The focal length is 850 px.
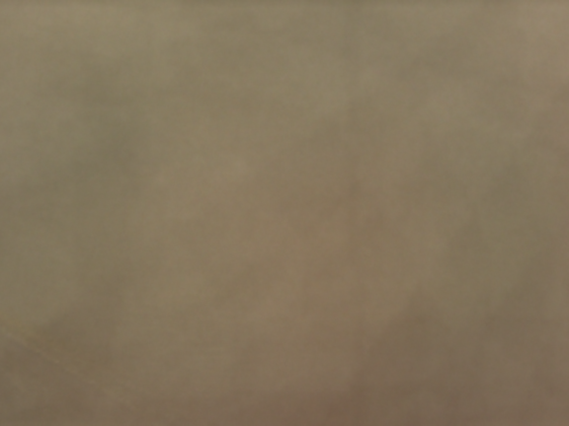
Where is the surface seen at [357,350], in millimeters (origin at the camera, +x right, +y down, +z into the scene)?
(36, 69, 424)

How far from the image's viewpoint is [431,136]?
0.457 metres

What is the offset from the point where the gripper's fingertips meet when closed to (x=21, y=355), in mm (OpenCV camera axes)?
(-28, 42, 200)

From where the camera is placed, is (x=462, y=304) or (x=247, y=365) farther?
(x=462, y=304)

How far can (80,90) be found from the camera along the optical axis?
0.379 metres

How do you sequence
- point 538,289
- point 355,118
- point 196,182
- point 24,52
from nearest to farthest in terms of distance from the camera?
point 24,52, point 196,182, point 355,118, point 538,289

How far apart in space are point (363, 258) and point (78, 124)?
0.507 feet

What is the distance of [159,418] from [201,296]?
57 mm

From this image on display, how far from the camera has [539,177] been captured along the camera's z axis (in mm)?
486

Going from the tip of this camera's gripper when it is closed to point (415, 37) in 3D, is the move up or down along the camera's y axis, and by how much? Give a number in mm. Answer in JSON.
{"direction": "up", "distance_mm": 113}

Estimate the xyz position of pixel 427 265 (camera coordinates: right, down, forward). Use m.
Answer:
(0.075, 0.028, 0.447)

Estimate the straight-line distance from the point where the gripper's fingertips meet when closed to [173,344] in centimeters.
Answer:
23.4

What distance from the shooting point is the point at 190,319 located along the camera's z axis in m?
0.389

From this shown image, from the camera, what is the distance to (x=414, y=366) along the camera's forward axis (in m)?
0.438

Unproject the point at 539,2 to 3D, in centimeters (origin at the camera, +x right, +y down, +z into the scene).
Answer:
(15.0, -12.4, 50.0)

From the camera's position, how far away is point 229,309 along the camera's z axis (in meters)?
0.398

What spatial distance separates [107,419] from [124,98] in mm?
143

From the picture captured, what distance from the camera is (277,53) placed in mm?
422

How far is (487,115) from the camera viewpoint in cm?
47.5

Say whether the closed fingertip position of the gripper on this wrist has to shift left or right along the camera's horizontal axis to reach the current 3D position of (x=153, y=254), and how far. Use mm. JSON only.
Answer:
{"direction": "right", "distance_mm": 23}

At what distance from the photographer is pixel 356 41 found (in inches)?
17.44

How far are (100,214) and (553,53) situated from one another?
0.286 meters

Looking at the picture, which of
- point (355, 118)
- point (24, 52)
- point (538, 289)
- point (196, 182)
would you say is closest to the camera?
point (24, 52)

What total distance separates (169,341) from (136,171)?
3.09 inches

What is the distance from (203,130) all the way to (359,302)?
11.6 centimetres

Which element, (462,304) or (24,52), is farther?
(462,304)
